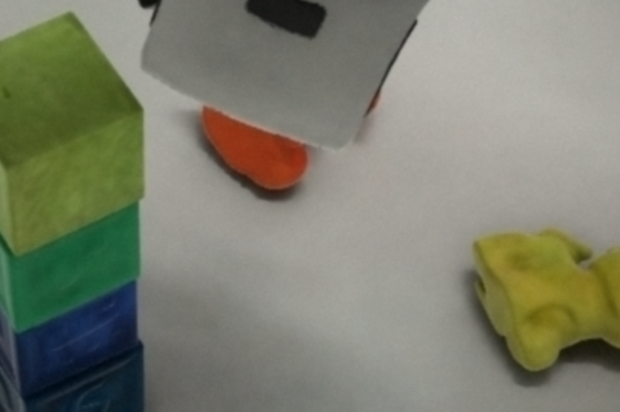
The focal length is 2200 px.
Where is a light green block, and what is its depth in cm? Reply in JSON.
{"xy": [67, 119], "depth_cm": 77.1}
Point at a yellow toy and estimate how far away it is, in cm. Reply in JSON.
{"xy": [538, 295], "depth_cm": 94.9}
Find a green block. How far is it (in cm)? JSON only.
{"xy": [115, 257], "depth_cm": 83.8}
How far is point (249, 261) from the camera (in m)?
0.994
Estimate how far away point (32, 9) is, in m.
1.081
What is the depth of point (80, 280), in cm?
83.7
